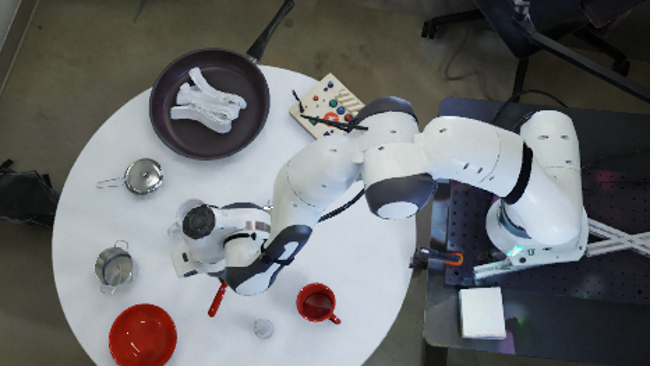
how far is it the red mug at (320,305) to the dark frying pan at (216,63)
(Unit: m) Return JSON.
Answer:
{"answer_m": 0.70}
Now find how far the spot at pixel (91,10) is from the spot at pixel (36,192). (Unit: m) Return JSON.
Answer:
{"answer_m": 0.89}
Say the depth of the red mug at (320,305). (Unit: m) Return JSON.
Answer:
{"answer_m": 1.98}
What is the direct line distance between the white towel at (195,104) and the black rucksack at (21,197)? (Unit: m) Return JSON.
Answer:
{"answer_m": 0.74}
